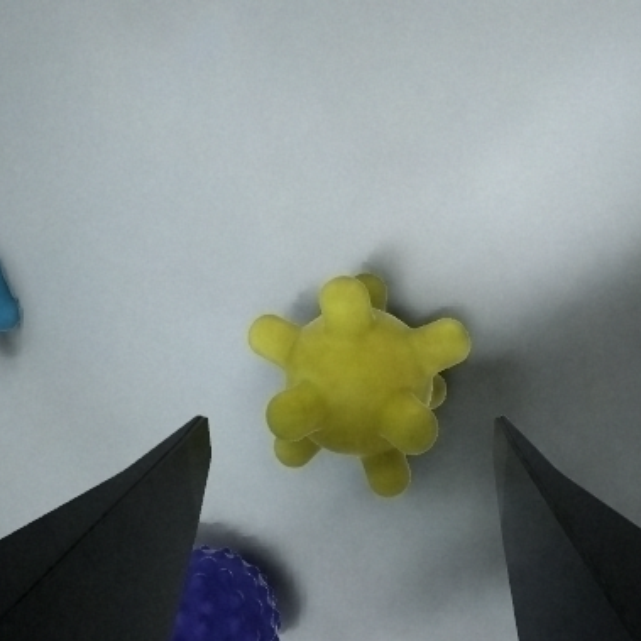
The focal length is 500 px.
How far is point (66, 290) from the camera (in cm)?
24.2
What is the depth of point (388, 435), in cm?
14.0
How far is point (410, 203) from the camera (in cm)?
17.2
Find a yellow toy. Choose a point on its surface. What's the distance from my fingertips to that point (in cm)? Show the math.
Where the fingertips would meet: pixel (351, 437), depth ≈ 12.8 cm
Yellow toy: pixel (391, 393), depth ≈ 14.5 cm
Forward = object depth - fingertip depth = 14.5 - 12.8 = 1.7 cm
Right of the fingertips ≈ 1.0 cm
Down from the fingertips ≈ -0.9 cm
Total distance = √(forward² + right² + down²) = √(1.7² + 1.0² + (-0.9)²) = 2.2 cm
